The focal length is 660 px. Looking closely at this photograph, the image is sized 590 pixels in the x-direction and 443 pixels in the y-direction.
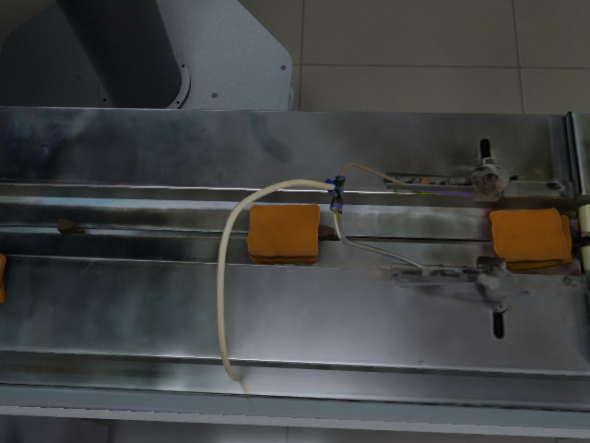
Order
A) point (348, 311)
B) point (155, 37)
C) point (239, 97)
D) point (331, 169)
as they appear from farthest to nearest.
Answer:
1. point (239, 97)
2. point (155, 37)
3. point (331, 169)
4. point (348, 311)

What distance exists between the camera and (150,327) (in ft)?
2.56

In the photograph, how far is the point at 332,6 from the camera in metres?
1.92

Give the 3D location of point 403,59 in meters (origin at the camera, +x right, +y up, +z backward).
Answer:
(0.305, 0.456, -1.851)

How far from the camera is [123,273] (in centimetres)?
80.6

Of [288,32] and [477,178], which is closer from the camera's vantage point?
[477,178]

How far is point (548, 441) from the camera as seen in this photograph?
1481 millimetres

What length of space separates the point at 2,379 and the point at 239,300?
307mm

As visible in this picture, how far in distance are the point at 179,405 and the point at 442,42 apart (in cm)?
141.7

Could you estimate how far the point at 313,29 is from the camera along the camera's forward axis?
1896mm

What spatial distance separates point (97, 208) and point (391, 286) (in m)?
0.40

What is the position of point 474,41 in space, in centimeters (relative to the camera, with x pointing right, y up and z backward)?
(50.9, 50.9, -186.5)

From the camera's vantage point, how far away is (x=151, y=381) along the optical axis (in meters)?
0.80

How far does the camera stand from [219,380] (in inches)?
31.23

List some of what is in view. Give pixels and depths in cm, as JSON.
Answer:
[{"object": "toast slices", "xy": [311, 260], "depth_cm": 82.7}, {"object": "orange slab", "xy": [538, 245], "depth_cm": 81.0}, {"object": "cream hose", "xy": [222, 337], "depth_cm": 64.7}]

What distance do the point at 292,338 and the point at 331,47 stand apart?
4.182ft

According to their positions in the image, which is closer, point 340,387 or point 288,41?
point 340,387

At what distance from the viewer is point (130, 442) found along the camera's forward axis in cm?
150.7
